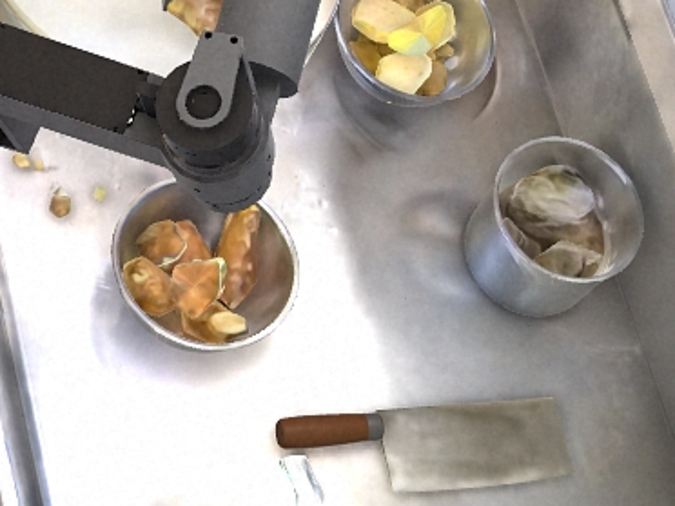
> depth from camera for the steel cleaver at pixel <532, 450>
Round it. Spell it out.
one hundred fifty centimetres
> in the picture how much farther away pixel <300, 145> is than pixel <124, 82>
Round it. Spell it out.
fifty centimetres
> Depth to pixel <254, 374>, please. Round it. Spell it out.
one hundred forty-five centimetres
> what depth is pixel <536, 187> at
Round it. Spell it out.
one hundred fifty-four centimetres
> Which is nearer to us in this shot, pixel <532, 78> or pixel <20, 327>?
pixel <20, 327>
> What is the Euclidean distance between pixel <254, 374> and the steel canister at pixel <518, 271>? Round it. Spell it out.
twenty-seven centimetres
